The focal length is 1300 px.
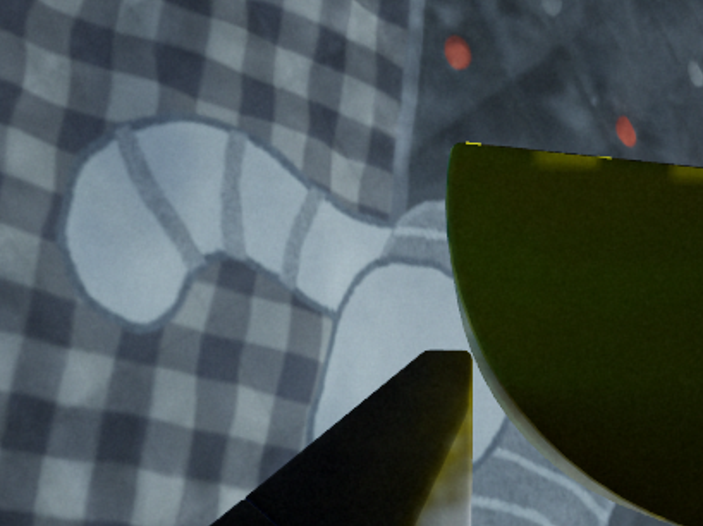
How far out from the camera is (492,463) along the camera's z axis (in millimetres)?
325

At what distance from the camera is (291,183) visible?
30.1 centimetres

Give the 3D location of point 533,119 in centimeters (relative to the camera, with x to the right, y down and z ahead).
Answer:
(5.1, -4.0, 36.1)

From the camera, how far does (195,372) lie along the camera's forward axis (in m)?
0.274

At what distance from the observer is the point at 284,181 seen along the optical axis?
0.300 meters

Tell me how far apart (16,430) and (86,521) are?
0.022 meters

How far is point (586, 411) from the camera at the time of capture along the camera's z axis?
0.327ft

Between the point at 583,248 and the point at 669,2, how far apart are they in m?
0.337

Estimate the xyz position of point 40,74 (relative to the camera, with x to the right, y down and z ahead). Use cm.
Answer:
(-6.4, -3.9, 27.1)

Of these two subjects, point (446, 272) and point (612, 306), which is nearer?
point (612, 306)

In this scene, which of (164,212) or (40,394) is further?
(164,212)

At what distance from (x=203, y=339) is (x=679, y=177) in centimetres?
18.7

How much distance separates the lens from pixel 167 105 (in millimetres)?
285

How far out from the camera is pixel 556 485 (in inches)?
13.13

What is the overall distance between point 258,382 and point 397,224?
6.1 centimetres

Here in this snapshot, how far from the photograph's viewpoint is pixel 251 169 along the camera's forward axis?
0.294 meters

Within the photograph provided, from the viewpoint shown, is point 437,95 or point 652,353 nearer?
point 652,353

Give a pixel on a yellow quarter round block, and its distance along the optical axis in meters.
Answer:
[654, 305], 0.100 meters
